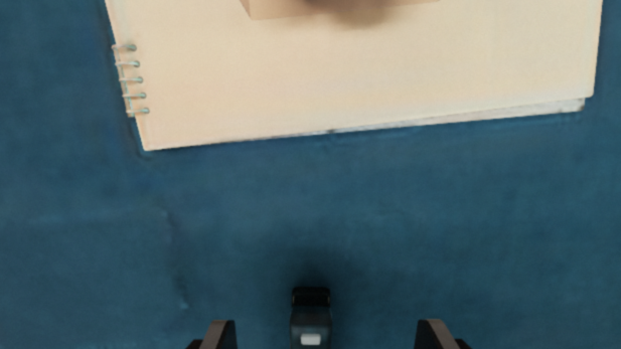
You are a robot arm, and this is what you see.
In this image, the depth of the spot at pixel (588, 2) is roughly 13.6 centimetres.
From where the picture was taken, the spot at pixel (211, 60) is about 14.4 centimetres away.
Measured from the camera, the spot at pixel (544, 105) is 15.5 centimetres away.
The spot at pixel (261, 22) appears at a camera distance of 13.9 centimetres.
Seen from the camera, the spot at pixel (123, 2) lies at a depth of 13.7 centimetres.
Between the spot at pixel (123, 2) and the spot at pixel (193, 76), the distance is 5.8 centimetres.
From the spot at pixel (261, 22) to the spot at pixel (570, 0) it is 18.4 centimetres.
